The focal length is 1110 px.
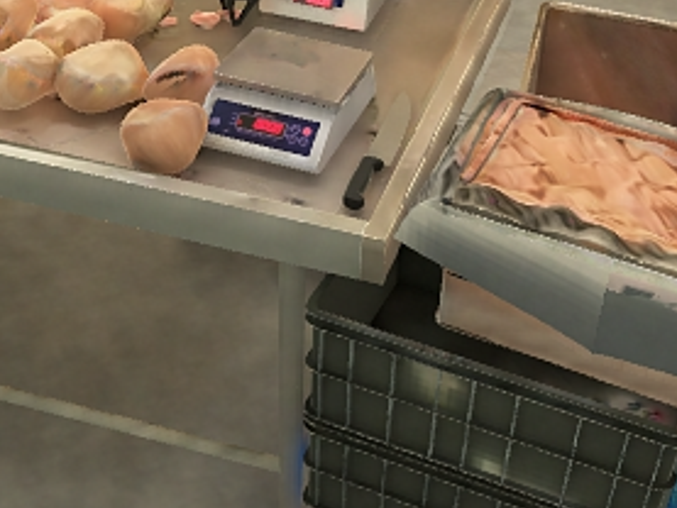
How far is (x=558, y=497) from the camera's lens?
169.9cm

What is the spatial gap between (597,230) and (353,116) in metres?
0.580

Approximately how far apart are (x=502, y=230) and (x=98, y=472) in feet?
4.054

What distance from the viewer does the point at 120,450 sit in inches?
94.75

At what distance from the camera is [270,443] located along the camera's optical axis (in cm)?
242.9

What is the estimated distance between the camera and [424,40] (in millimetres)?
2177

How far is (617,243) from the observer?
1447mm

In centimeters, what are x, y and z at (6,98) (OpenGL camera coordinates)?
(-54.3, 25.7, -187.5)

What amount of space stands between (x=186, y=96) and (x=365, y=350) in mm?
539

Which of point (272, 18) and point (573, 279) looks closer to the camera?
point (573, 279)

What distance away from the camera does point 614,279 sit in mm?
1415

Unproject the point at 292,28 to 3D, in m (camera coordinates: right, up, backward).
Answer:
(-0.090, 0.447, -2.193)

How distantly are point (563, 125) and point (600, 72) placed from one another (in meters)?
1.139

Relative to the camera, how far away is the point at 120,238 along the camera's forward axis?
9.699 feet

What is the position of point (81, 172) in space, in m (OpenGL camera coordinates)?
(-0.386, 0.125, -1.723)

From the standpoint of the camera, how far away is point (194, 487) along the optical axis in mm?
2335

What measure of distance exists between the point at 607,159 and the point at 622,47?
118.1 centimetres

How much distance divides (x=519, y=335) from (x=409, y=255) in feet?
1.615

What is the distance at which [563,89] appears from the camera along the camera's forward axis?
2.832 metres
